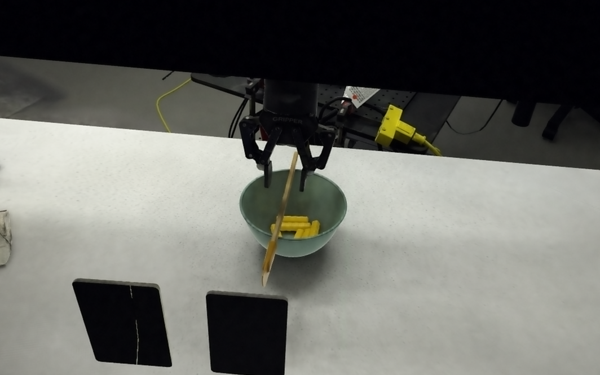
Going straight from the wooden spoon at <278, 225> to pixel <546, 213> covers 52 cm.
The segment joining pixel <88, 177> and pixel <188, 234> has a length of 25 cm.
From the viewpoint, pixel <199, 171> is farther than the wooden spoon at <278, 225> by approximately 26 cm.
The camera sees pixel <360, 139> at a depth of 255 cm.
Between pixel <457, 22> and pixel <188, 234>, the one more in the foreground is pixel <457, 22>.
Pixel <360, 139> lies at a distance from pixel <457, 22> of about 226 cm.
